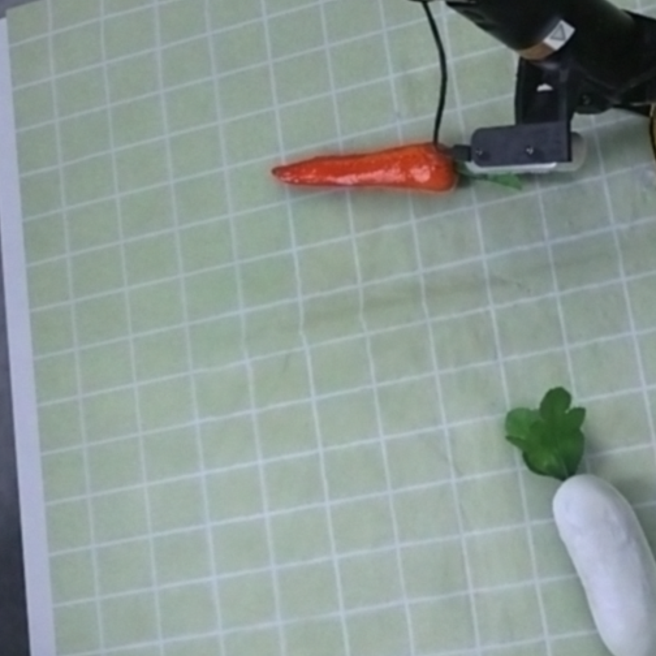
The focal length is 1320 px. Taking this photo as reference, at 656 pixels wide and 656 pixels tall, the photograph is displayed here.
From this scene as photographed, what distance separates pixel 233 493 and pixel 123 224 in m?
0.24

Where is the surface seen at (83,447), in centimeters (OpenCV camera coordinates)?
(-18.8, 9.2, 102.7)

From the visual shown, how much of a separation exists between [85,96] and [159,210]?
12.5cm

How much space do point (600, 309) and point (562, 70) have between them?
0.19 metres

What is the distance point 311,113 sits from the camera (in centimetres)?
102.6

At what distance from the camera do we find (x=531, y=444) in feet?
2.81

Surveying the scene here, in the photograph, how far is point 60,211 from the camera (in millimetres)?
1081

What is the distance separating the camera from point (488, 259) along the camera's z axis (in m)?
0.95

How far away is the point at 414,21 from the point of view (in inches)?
39.95

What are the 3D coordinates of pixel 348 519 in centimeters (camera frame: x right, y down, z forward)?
(1.5, 13.8, 94.4)

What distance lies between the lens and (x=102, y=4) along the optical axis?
3.647 ft

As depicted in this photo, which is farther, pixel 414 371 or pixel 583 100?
pixel 414 371

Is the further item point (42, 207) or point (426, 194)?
point (42, 207)

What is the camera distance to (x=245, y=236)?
102.1 centimetres

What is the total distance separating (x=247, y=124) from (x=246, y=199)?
0.06 m

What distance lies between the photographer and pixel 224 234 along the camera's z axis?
3.371 feet

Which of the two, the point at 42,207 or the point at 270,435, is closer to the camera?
the point at 270,435
